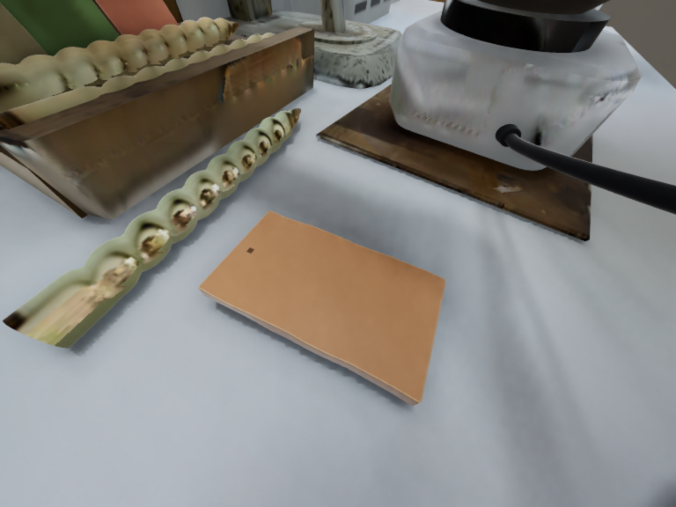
The distance from the camera to the dark brown board at (403, 150) is 0.18 m.
The distance from the camera to the green twisted candle at (62, 304) is 0.08 m.
The distance from the camera to the white hot plate at (467, 79) is 0.14 m.
The distance from the camera to the black power cable at (661, 191) is 0.06 m.
The distance from the camera to the peach slab at (345, 302) is 0.09 m.
The distance from the camera to the wooden tray at (62, 147) is 0.10 m.
In this image, the depth of the upright cylinder at (330, 15) is roughly 0.28 m.
In terms of distance to the camera, between point (111, 265) and point (12, 36) the larger belongs to point (12, 36).
